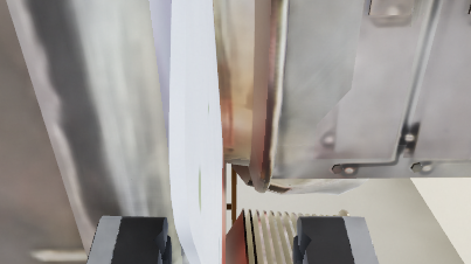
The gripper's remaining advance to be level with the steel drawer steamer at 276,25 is 10.1 centimeters.
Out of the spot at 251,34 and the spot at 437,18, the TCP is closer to the spot at 251,34.
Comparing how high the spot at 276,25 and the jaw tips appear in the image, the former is higher.
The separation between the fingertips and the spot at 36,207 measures 6.3 centimeters.
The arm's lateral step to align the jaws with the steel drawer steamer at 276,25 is 1.9 centimeters to the right.
